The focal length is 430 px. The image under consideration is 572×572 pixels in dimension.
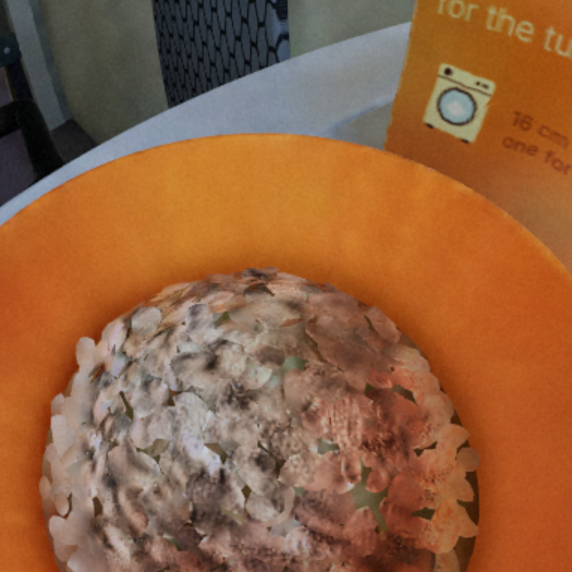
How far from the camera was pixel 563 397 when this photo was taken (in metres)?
0.058

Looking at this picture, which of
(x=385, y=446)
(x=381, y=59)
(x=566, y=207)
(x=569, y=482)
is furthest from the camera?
(x=381, y=59)

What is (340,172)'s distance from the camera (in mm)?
86

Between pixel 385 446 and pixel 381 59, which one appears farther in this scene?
pixel 381 59

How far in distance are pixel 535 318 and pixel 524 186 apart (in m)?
0.068

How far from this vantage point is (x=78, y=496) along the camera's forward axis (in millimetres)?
73

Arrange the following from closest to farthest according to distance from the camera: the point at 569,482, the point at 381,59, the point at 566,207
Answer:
the point at 569,482, the point at 566,207, the point at 381,59

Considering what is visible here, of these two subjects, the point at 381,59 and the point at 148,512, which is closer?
the point at 148,512

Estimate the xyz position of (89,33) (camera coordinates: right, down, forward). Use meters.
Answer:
(-0.663, -0.787, 1.137)

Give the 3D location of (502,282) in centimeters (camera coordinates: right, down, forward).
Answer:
(3.9, 0.0, 7.1)

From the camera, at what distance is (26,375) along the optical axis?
0.084 metres

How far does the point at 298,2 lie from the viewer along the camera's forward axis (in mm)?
503

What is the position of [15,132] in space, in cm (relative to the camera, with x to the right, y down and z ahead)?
(-29.1, -15.4, 37.8)

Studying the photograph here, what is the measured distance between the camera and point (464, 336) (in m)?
0.083

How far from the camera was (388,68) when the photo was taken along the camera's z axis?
24.7cm

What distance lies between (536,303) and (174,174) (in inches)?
2.99

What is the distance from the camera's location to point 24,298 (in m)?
0.082

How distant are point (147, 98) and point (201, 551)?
3.909 feet

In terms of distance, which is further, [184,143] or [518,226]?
[184,143]

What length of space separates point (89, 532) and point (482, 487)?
7.9cm

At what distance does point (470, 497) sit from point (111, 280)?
0.091 m

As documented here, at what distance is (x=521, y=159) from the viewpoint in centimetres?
11.0

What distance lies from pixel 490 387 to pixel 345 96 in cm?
19.1
